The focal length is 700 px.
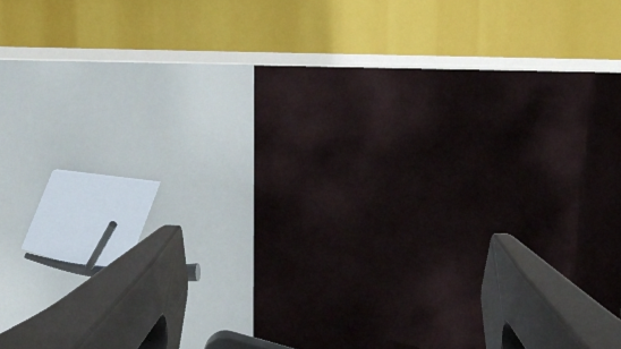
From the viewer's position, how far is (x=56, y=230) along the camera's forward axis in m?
0.923

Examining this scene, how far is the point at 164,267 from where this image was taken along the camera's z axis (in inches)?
4.05

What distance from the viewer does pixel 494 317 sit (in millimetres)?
109

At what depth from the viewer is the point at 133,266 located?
0.094m

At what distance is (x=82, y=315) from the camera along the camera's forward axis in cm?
7.9

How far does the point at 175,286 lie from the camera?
110 mm

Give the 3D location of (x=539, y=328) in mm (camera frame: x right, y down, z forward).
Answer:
(29, 19, 87)

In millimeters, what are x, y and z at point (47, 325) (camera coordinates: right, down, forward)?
(-28, 16, 77)

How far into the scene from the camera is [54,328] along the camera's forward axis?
0.251 ft

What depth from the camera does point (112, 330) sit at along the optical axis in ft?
0.271

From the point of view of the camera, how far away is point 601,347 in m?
0.073

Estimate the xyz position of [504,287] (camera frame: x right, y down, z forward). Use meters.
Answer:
(0.029, 0.017, 0.103)
